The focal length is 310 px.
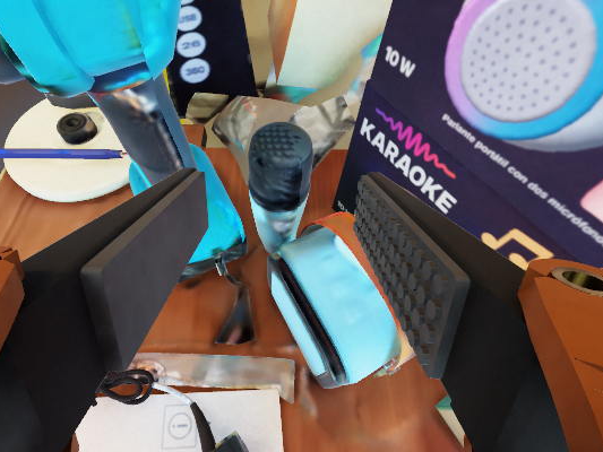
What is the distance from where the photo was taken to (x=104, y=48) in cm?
9.2

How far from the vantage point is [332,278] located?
0.17 m

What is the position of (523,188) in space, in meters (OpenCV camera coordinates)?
(0.091, -0.016, 0.134)

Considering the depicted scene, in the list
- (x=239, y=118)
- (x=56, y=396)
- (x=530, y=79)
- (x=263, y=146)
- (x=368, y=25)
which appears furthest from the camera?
(x=368, y=25)

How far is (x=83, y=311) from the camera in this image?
4.4 centimetres

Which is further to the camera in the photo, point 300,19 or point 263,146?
point 300,19

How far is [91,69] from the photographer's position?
97 mm

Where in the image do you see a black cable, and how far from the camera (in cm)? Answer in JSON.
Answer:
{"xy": [197, 411], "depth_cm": 19.2}

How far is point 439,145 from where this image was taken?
160 millimetres

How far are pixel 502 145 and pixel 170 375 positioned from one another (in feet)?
0.78

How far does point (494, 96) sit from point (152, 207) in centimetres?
13.1

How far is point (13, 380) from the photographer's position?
3.3 centimetres

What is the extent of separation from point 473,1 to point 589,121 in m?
0.06

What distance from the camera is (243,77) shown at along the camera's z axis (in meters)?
0.40

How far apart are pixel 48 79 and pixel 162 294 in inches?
3.17

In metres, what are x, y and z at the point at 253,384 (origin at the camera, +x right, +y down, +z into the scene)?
(-0.034, 0.111, 0.217)

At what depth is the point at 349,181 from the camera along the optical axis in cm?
24.8

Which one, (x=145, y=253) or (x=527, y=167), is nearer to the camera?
(x=145, y=253)

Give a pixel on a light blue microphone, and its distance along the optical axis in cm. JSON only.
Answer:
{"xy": [273, 213], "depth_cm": 19.3}

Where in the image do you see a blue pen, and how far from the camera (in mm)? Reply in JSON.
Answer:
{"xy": [42, 153], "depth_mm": 275}
